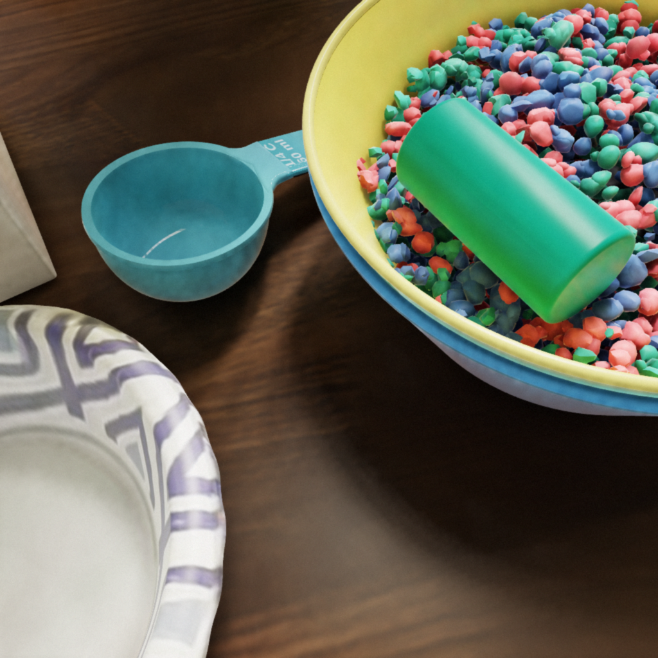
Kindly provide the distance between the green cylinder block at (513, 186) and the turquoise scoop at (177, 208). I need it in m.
0.137
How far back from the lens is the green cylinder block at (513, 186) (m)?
0.156
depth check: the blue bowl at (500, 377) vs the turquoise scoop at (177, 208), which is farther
turquoise scoop
